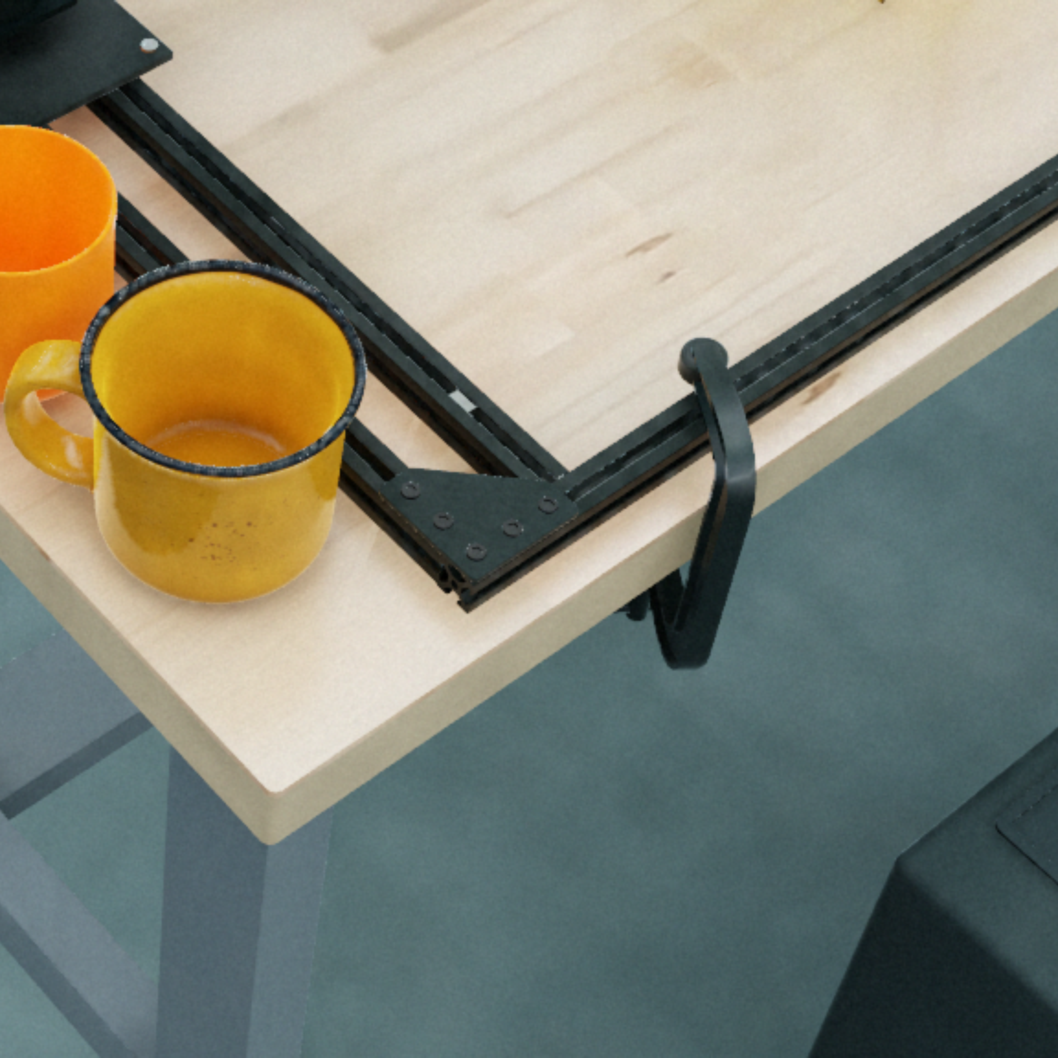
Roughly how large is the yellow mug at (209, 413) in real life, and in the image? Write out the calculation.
Actual size ≈ 13.1 cm
Edges: (106, 299), (325, 542)
Apparent size = √((325 − 106)² + (542 − 299)²) = 327 px
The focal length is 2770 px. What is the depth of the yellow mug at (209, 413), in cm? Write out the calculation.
Distance from the camera = focal length × actual size / apparent size = 2770 × 13.1 / 327 = 111.0 cm
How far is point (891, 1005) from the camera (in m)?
1.565
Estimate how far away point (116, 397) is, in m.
1.117
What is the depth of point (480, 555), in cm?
111.5
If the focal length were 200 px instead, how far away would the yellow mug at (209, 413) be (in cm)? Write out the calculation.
Distance from the camera = focal length × actual size / apparent size = 200 × 13.1 / 327 = 8.0 cm
